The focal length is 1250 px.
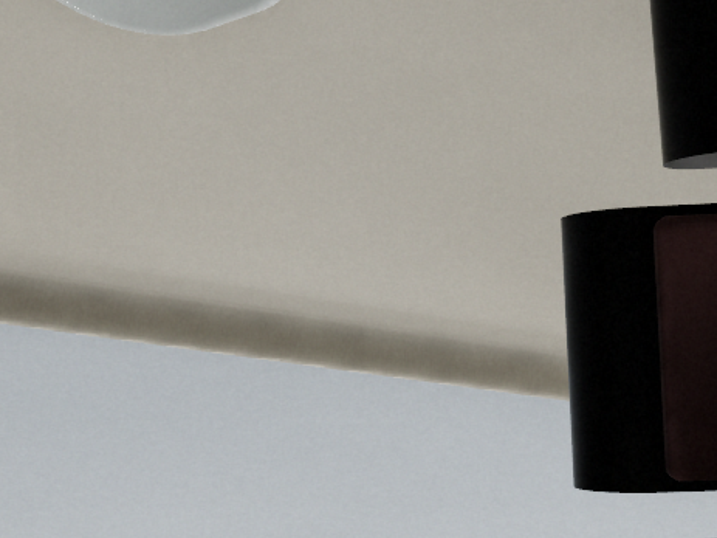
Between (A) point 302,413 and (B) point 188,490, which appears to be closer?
(A) point 302,413

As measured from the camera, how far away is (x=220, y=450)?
45.4 cm

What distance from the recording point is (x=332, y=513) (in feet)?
1.67

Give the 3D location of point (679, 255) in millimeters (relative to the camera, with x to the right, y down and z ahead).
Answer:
(28, -1, 110)

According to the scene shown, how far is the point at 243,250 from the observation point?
0.33 meters

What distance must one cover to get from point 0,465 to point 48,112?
9.19 inches

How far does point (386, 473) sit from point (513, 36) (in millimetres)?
252

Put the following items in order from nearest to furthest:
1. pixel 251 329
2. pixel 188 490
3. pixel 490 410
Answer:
pixel 251 329, pixel 490 410, pixel 188 490

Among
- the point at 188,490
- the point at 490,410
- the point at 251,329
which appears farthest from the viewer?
the point at 188,490

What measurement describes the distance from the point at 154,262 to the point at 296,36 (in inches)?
3.96

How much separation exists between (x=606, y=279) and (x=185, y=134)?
0.18 metres

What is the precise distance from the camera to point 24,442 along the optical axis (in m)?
0.45

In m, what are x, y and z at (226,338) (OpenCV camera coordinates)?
(-0.037, 0.019, 0.349)

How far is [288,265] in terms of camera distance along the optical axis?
1.089ft

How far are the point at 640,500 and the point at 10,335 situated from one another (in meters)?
0.25

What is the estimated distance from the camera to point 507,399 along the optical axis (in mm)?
409

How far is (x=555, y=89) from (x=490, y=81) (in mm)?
14

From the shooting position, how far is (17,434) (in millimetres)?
447

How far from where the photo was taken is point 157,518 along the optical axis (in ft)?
1.71

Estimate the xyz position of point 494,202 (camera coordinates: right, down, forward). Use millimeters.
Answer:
(33, -16, 303)

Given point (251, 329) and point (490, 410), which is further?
point (490, 410)

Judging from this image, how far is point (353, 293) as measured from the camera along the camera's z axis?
0.34 metres
